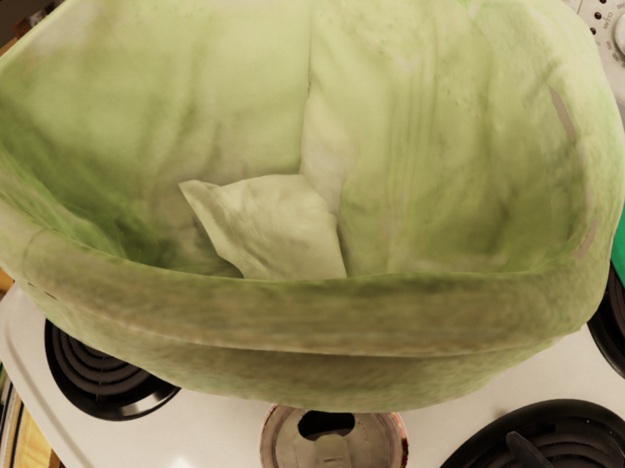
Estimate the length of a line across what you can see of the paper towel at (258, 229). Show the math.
True span ≈ 10.2 cm
Edges: (207, 233), (336, 224)
Span in pixels = √((336 − 207)² + (233 − 224)²) = 129 px
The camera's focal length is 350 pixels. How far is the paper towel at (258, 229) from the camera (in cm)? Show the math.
Depth = focal length × true span ÷ span in pixels = 350 × 10.2 ÷ 129 = 27.7 cm
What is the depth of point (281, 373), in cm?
8.2
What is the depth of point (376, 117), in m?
0.202
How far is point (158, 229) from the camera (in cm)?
26.0
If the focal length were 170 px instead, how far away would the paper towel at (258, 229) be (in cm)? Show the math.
Depth = focal length × true span ÷ span in pixels = 170 × 10.2 ÷ 129 = 13.4 cm
